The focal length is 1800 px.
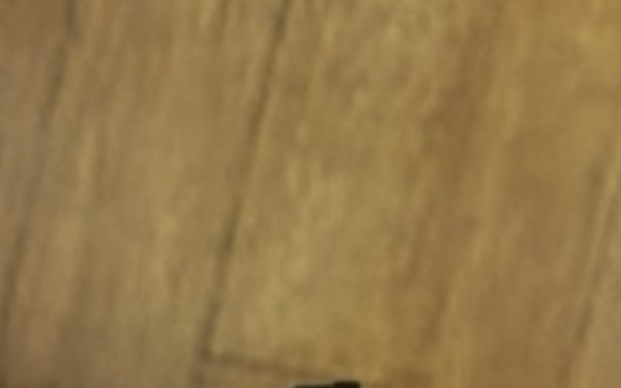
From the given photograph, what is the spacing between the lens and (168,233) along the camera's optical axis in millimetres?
1266

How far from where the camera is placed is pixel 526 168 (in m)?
1.302

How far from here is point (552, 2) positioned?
4.207ft

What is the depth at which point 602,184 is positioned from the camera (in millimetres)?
1314

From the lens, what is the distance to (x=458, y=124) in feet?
4.222

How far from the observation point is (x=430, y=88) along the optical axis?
4.195 feet

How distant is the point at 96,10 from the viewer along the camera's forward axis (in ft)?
4.034

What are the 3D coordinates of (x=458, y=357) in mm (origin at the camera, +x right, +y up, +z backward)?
(109, -120, -1320)

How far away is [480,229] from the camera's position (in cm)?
130.4

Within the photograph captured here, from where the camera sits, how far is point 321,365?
1302mm
